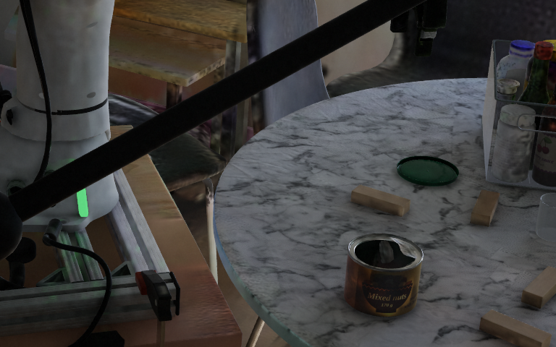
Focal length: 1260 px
What depth does the camera see the tin at (372, 288) at (metres)? Leave out the unit.
1.39
What's the straight distance from the tin at (372, 288) over to the clear organizer at (537, 151) (metres)? Leave out the unit.
0.43
I need the actual distance from the bottle at (540, 55) to the green lid at (421, 173), not the on-screen one. Answer in metres. Leave out the unit.
0.23
